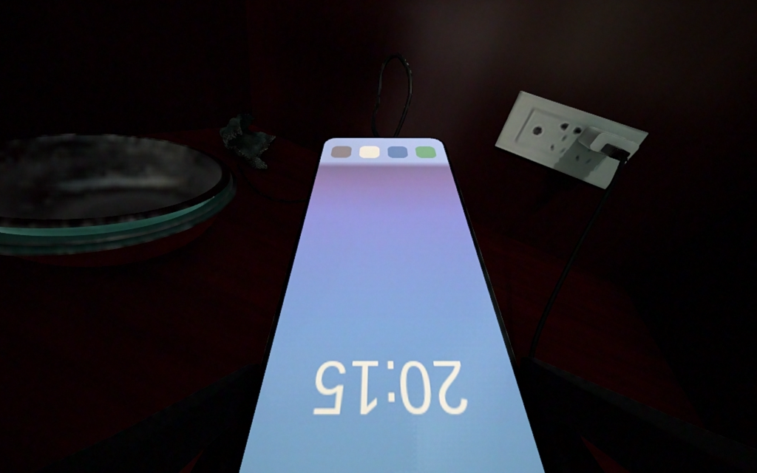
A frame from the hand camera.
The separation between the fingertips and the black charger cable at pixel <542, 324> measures 20.9cm.
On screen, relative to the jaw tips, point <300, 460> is lower.
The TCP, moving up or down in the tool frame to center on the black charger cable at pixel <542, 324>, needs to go 6.6cm down.
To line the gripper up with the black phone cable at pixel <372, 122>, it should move 0.7cm to the left and 10.1cm up.
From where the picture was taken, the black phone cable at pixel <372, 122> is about 16.9cm away.
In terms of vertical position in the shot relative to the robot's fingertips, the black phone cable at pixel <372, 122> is further up.
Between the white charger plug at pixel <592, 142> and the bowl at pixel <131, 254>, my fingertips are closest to the bowl.
